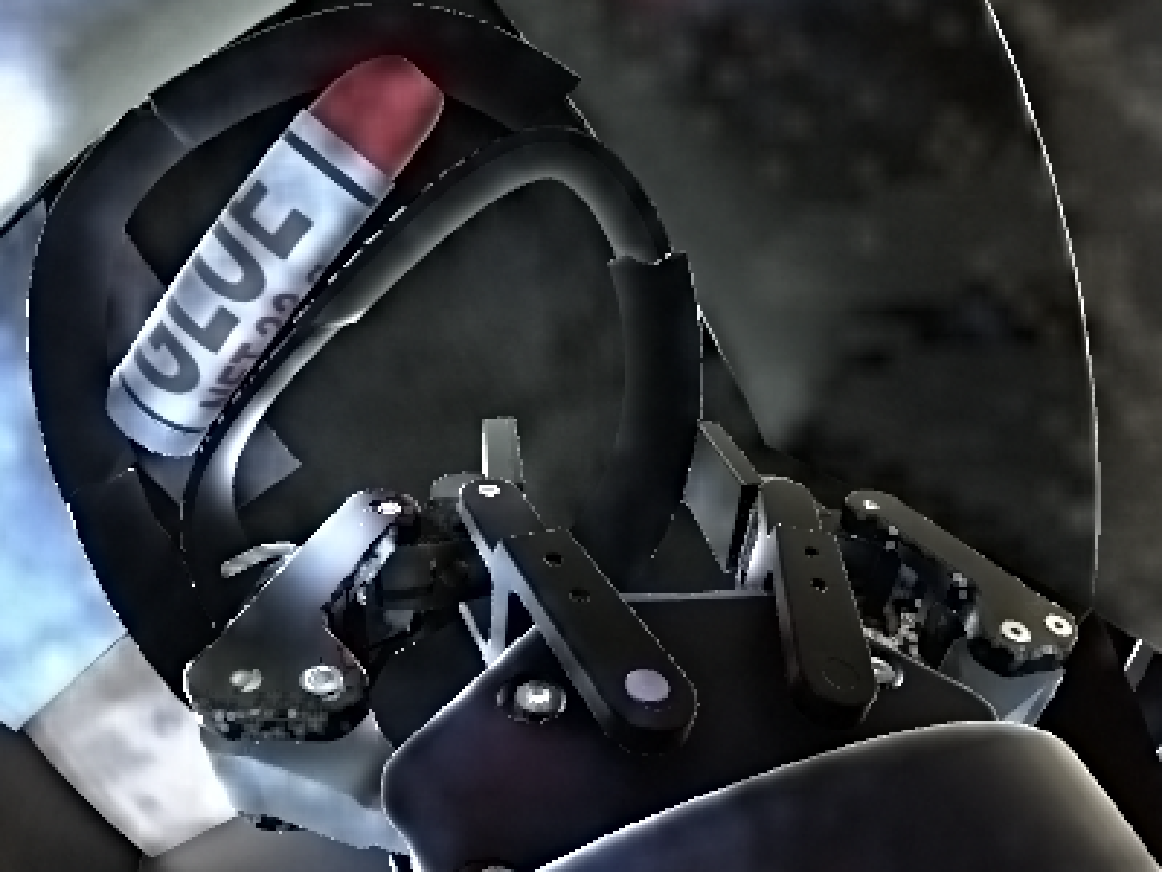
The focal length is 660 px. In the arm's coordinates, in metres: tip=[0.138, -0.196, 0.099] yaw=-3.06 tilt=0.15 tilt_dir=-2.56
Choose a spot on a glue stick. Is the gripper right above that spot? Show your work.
Glue stick: pixel (338, 149)
Going straight down, the gripper lands at: (553, 400)
Gap right in the image ≈ -0.068 m
Gap up in the image ≈ 0.076 m
Image right, in the arm's axes = (cos(yaw), sin(yaw)) = (cos(-3.06), sin(-3.06)) = (-0.997, -0.082)
Image up, in the arm's axes = (-sin(yaw), cos(yaw)) = (0.082, -0.997)
Move = gap right * image right + gap up * image up = -0.068 * (-0.997, -0.082) + 0.076 * (0.082, -0.997) = (0.074, -0.070) m
Goal = tip + move = (0.138, -0.196) + (0.074, -0.070) = (0.212, -0.266) m
Distance to move = sqrt(0.074^2 + (-0.070)^2) = 0.102 m
Lined up (within 0.02 m)? 0.102 >= 0.02, so no
